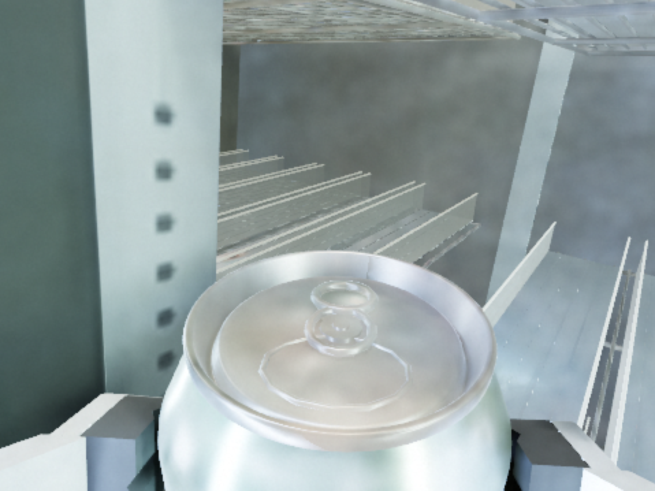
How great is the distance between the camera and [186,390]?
0.214 ft

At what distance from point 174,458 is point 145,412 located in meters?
0.02

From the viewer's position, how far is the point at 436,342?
0.243 ft

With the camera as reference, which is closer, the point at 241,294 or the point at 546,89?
the point at 241,294

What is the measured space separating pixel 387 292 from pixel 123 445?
0.184 feet

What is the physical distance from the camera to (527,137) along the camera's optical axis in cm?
56.2

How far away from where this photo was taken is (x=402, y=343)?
0.07 metres

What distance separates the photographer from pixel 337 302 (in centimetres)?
8.5

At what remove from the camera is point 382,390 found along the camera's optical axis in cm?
6.3

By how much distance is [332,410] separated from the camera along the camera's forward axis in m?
0.06

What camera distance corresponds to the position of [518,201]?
0.58 metres

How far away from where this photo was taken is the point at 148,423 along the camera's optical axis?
7.5cm

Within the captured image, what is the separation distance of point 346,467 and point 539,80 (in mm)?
618

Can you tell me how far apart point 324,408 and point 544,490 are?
0.04 m

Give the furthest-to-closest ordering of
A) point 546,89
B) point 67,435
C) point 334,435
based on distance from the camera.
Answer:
point 546,89 → point 67,435 → point 334,435

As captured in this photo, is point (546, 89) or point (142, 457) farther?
point (546, 89)

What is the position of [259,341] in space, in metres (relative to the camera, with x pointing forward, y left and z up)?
(0.073, 0.012, -0.017)

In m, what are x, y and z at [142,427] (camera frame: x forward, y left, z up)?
(0.074, 0.032, -0.032)

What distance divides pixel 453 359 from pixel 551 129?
0.58 metres

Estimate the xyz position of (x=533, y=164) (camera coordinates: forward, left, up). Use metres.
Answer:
(0.563, -0.288, 0.112)

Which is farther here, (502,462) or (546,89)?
(546,89)

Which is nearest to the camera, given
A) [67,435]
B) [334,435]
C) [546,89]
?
[334,435]

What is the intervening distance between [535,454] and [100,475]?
0.07 m
